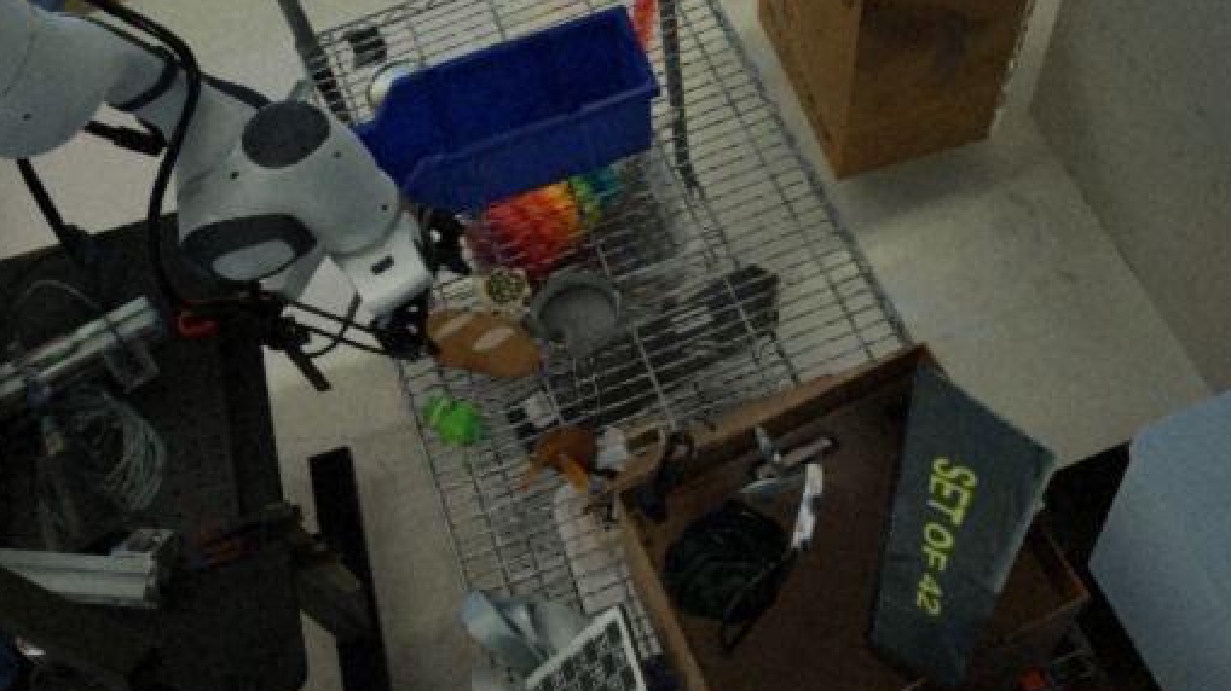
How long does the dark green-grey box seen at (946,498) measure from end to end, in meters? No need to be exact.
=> About 0.2m
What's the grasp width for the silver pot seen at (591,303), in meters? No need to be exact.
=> About 0.1m
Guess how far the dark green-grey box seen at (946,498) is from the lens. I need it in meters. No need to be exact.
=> About 1.0m
